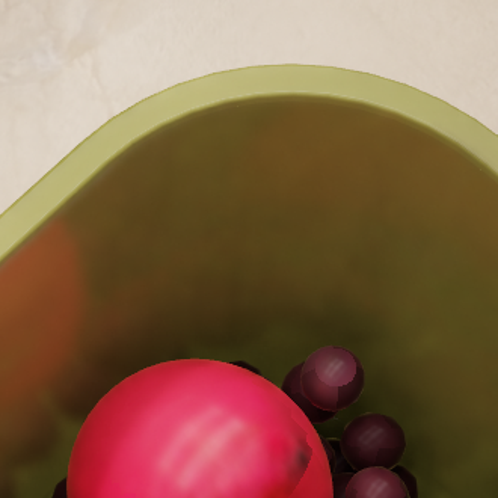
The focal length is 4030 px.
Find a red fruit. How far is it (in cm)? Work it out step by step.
Location: (148, 454)
Edges: (67, 475), (331, 480)
Size in pixels = √((331 - 67)² + (480 - 475)²) = 264 px
True size ≈ 7.2 cm
Depth = focal length × true size / size in pixels = 4030 × 7.2 / 264 = 109.9 cm
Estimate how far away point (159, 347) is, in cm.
114.8
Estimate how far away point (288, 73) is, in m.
1.046
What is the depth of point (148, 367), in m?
1.108
